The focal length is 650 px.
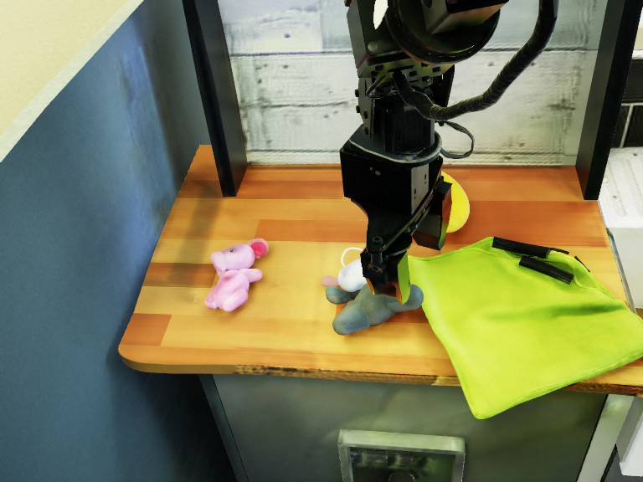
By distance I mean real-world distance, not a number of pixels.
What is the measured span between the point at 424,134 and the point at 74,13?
16.24 inches

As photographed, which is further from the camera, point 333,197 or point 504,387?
point 333,197

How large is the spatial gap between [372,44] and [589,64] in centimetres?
34.5

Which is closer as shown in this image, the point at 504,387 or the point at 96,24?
the point at 504,387

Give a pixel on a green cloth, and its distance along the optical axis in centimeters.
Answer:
(520, 348), 45.4 centimeters

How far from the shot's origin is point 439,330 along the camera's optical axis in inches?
18.21

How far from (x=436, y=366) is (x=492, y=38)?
0.28 meters

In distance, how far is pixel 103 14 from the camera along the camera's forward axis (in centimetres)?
60.9

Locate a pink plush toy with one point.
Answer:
(229, 288)

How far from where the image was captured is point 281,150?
64.6cm

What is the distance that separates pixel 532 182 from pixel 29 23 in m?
0.49

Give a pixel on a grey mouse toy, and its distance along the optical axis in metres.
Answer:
(371, 305), 0.477 metres

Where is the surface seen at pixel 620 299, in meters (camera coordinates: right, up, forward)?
(0.226, -0.044, 0.490)

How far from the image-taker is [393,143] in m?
0.37

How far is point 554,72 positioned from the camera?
554 millimetres

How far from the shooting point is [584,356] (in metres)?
0.45

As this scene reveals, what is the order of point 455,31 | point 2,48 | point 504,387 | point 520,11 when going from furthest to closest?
point 2,48
point 520,11
point 504,387
point 455,31

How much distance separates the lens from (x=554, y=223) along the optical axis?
1.830 ft

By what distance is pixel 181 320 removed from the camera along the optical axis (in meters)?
0.51

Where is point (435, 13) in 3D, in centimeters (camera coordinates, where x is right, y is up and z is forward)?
(4.4, 8.7, 24.8)
